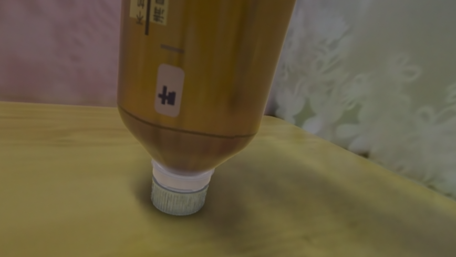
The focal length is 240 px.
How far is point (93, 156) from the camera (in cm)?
15.5
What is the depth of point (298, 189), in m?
0.182
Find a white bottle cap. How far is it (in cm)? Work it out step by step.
Position in the image: (180, 202)
Edges: (151, 192), (204, 200)
Size in pixels = sqrt((204 - 151)^2 + (200 - 192)^2) = 54 px
Physical size: about 2.7 cm
Depth = focal length * physical size / size in pixels = 240 * 2.7 / 54 = 12.0 cm
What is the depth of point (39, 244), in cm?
9.0
